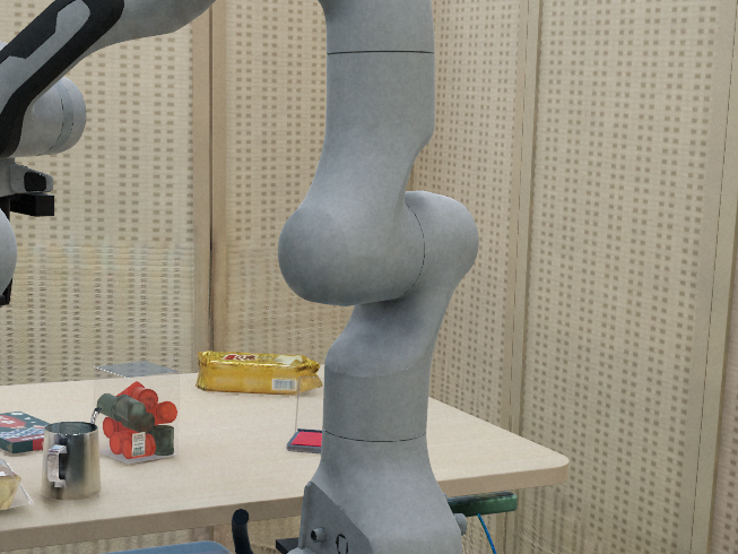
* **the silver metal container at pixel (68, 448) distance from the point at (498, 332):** 1.2 m
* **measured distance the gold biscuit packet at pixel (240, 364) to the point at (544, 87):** 0.8 m
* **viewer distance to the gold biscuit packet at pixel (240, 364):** 2.2 m
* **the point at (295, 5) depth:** 2.8 m
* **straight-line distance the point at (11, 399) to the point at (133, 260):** 0.6 m
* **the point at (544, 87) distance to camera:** 2.5 m
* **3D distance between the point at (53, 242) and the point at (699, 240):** 1.2 m
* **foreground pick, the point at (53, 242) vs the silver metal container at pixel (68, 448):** The silver metal container at pixel (68, 448)
